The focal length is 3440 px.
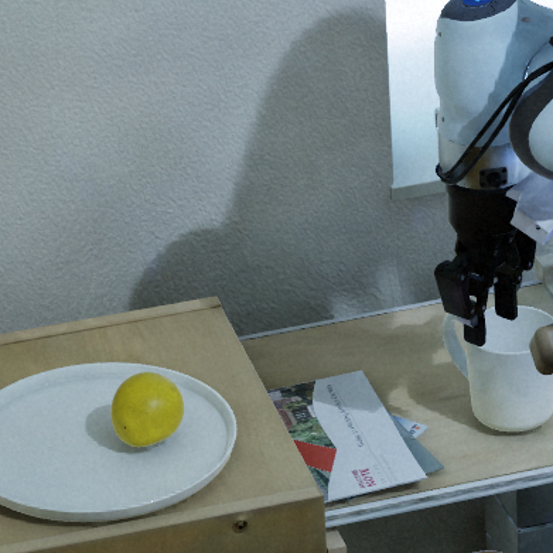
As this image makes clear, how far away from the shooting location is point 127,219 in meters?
3.564

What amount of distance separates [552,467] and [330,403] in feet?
0.790

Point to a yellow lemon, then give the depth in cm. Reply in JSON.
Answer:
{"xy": [142, 423], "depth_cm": 322.2}

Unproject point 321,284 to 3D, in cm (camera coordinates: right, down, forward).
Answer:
(4.8, 0.9, 365.2)

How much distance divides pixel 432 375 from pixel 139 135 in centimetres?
39.5

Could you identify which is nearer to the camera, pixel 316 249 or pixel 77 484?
pixel 77 484

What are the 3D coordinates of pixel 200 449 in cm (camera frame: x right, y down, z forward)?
(-7.2, 16.3, 324.5)

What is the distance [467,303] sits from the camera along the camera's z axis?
10.435 ft

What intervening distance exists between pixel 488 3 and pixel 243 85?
0.510 m

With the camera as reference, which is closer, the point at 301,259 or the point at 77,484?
the point at 77,484

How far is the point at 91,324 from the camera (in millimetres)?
3469

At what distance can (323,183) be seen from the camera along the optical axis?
141.54 inches

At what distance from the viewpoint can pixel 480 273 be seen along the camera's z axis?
319.6 centimetres

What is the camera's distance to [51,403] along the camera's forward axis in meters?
3.329

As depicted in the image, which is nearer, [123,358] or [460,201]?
[460,201]

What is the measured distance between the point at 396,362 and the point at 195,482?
0.356 metres

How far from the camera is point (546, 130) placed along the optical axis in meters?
2.982

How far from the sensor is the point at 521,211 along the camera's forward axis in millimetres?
3083
